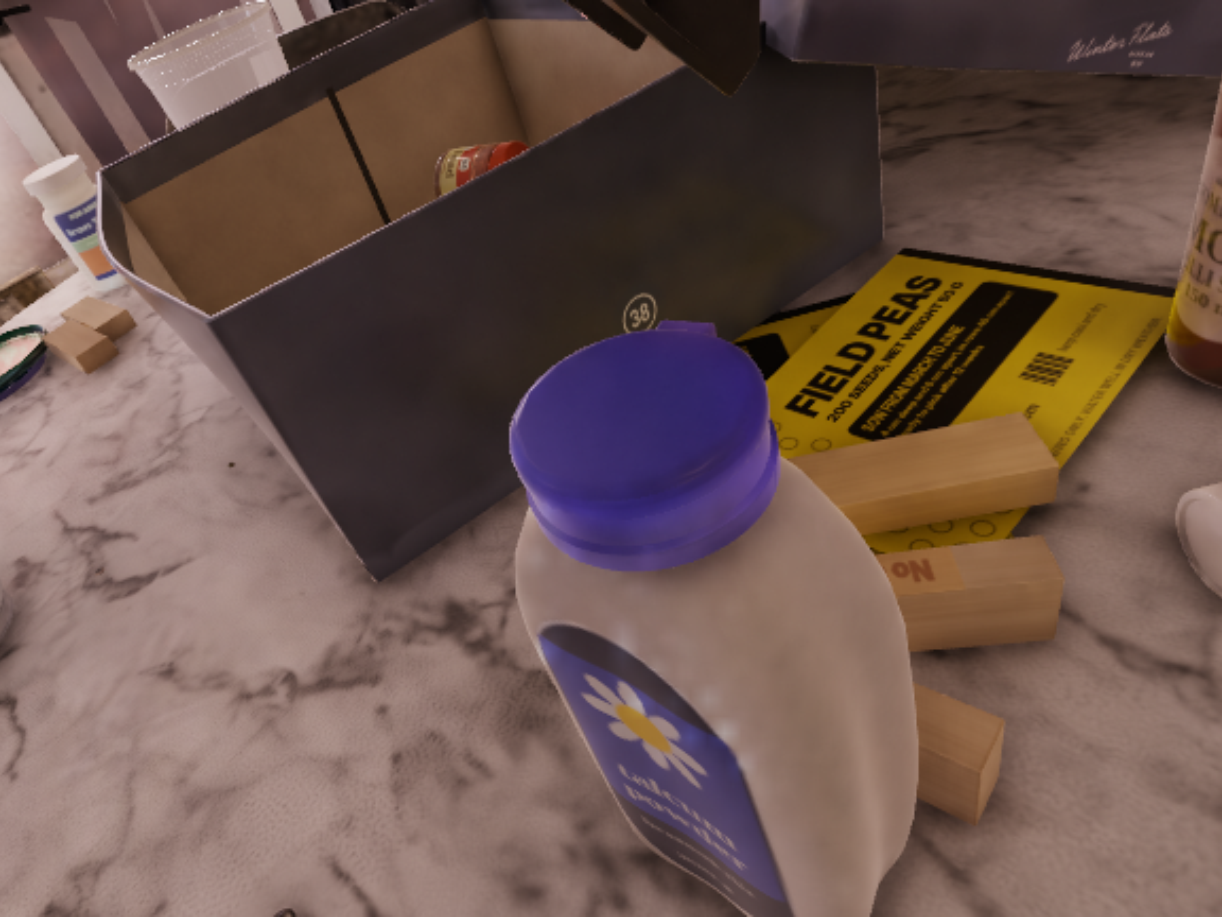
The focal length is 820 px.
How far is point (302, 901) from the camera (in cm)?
22.8
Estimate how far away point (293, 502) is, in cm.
37.0
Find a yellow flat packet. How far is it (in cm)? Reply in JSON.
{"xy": [760, 340], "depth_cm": 34.5}
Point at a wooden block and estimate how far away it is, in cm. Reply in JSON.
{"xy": [887, 495], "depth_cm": 24.1}
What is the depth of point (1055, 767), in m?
0.193
